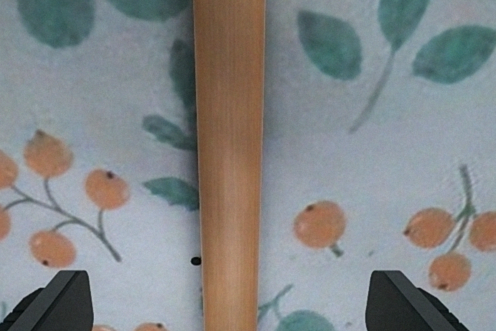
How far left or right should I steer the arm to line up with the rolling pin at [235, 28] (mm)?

2 mm right

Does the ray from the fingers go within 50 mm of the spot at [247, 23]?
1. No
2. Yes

1. No

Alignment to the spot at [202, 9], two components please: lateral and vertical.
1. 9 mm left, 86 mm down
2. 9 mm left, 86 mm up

2. 9 mm left, 86 mm up

